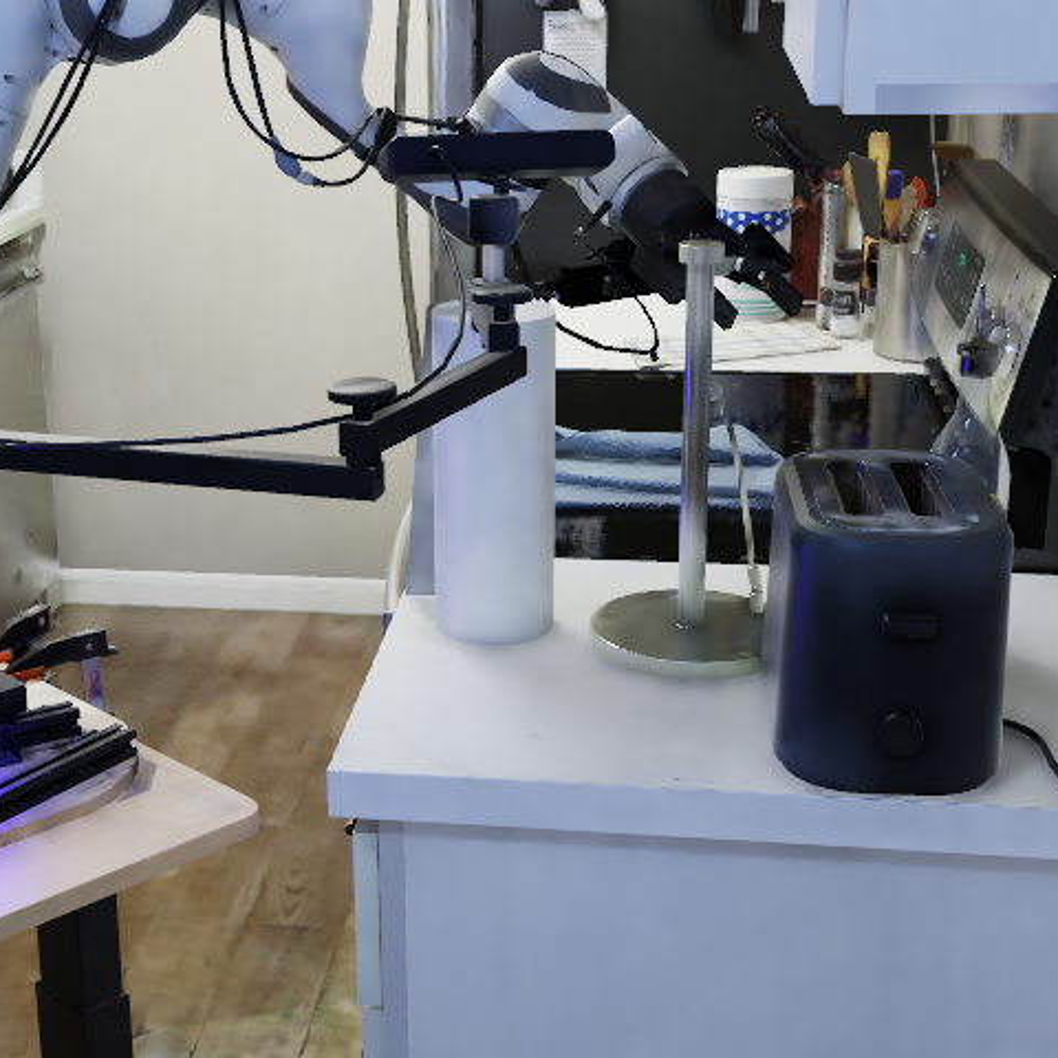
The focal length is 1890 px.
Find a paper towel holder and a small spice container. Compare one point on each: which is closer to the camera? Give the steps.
Paper towel holder: pixel (710, 631), depth ≈ 158.7 cm
Small spice container: pixel (845, 305), depth ≈ 262.7 cm
Comparison: 158.7 < 262.7
Answer: paper towel holder
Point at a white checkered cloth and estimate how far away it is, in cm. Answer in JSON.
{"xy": [739, 347], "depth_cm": 259.2}
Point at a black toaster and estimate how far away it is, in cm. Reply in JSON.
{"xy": [904, 660], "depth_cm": 129.5}
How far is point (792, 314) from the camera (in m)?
1.641
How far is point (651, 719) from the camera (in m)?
1.463
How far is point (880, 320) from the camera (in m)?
2.525
